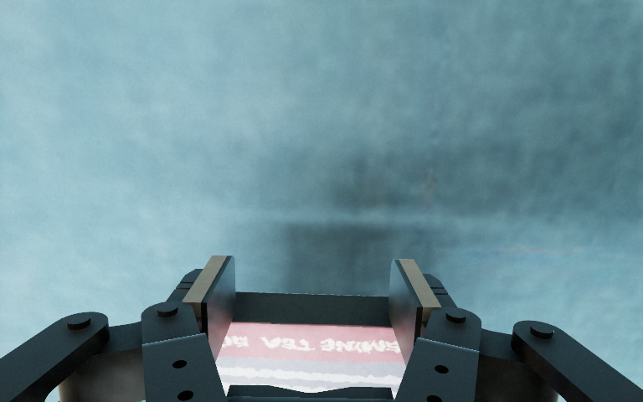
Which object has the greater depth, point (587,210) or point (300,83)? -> point (587,210)
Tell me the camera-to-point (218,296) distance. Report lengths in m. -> about 0.129 meters
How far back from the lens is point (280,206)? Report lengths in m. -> about 0.213 meters
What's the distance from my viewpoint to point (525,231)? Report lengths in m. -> about 0.219 meters
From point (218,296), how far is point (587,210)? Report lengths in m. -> about 0.180 meters
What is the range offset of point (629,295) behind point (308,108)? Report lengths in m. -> about 0.048 meters
